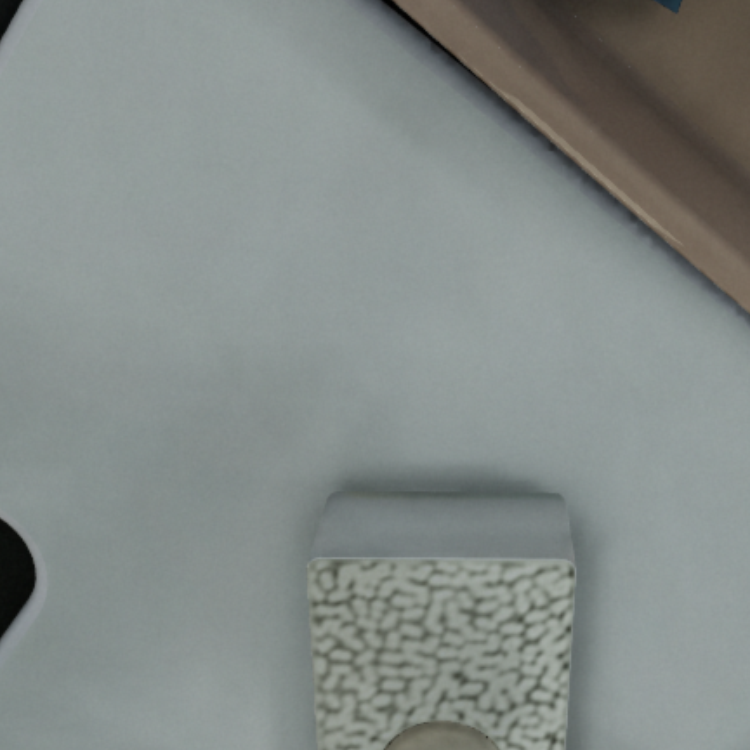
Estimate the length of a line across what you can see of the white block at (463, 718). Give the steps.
Real span ≈ 3.6 cm
Opposite edges: (315, 718), (567, 718)
Span in pixels = 567 - 315 = 252 px
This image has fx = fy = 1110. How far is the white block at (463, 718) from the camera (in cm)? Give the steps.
Distance = focal length × real span / span in pixels = 1110 × 3.6 / 252 = 15.9 cm
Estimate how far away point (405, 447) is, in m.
0.17
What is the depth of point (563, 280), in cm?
15.4
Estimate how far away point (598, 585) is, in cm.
17.5
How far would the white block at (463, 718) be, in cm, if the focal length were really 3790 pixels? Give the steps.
Distance = focal length × real span / span in pixels = 3790 × 3.6 / 252 = 54.1 cm
